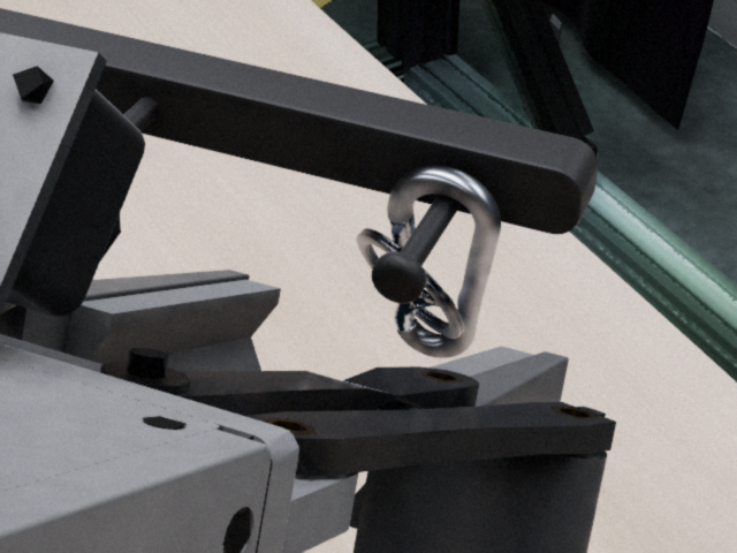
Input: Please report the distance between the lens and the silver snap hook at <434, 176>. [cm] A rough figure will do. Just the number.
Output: 32
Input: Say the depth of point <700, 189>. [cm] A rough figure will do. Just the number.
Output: 167
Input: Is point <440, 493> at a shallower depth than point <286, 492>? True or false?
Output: False.
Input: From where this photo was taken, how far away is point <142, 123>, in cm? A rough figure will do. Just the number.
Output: 34
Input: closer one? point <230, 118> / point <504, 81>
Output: point <230, 118>
